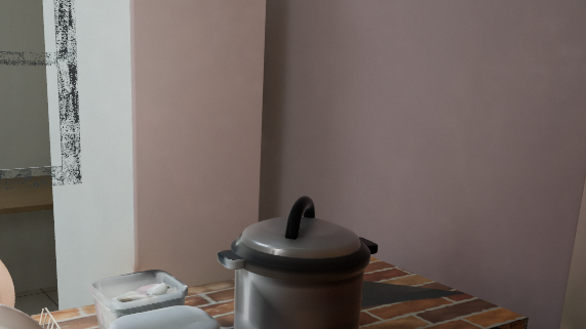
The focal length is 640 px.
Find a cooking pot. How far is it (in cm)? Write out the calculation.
Pixel: (308, 280)
Edge pixels: (226, 268), (362, 295)
Size in the image = √((362 − 226)² + (295 − 268)²) = 139 px
Physical size ≈ 25.3 cm
Depth = focal length × physical size / size in the image = 640 × 25.3 / 139 = 116.5 cm
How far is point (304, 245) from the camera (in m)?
1.104
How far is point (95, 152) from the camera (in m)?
2.103
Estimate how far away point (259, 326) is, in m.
1.148
